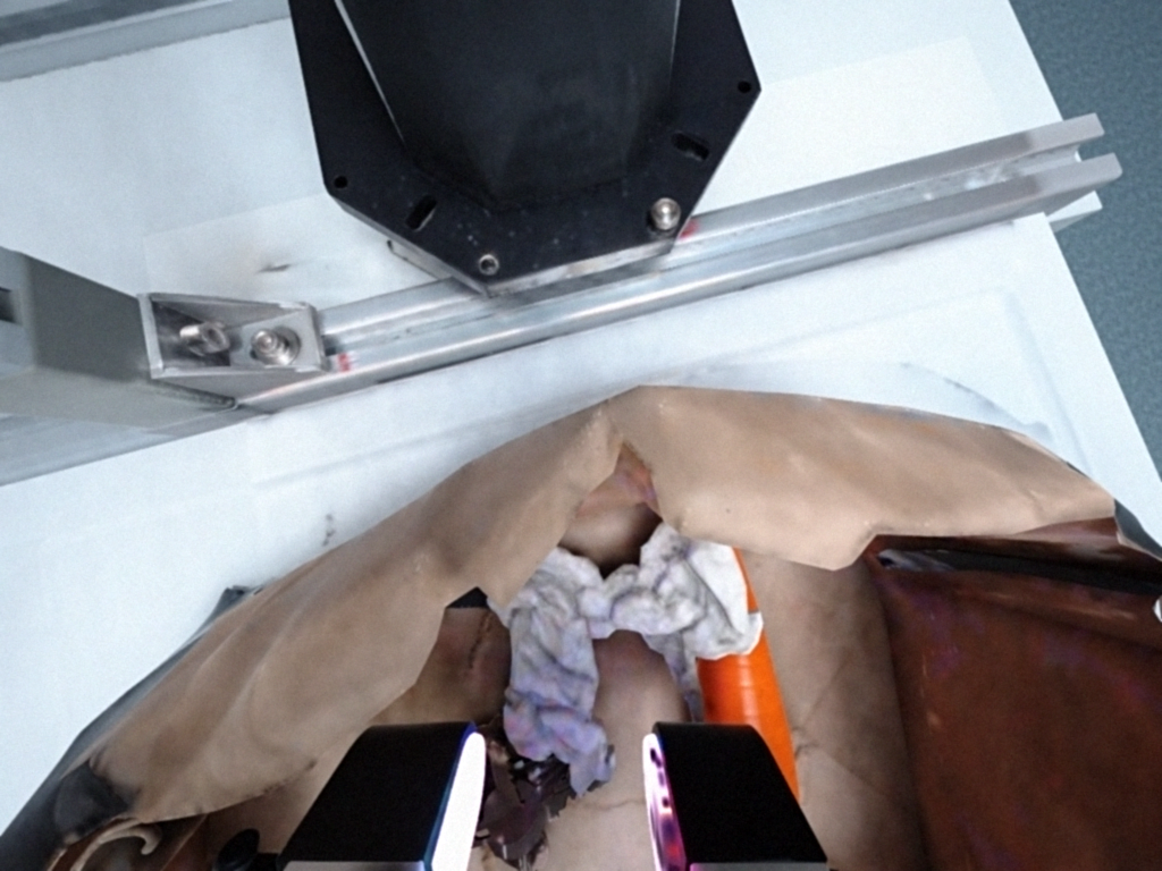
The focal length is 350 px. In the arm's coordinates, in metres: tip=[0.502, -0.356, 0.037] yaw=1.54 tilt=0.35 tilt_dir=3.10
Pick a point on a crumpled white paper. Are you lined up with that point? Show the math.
Crumpled white paper: at (571, 607)
Where the gripper would land: (566, 700)
Gap right in the picture ≈ 0.001 m
Gap up in the picture ≈ 0.026 m
Picture right, in the arm's axes = (cos(yaw), sin(yaw)) = (cos(1.54), sin(1.54)) = (0.031, 1.000)
Picture up, in the arm's axes = (-sin(yaw), cos(yaw)) = (-1.000, 0.031)
Move = gap right × picture right + gap up × picture up = 0.001 × (0.031, 1.000) + 0.026 × (-1.000, 0.031) = (-0.026, 0.002) m
New position = tip + move = (0.502, -0.356) + (-0.026, 0.002) = (0.476, -0.354) m
Length of the move = √((-0.026)² + 0.002²) = 0.026 m
Lined up (within 0.02 m)? 0.026 ≥ 0.02, so no
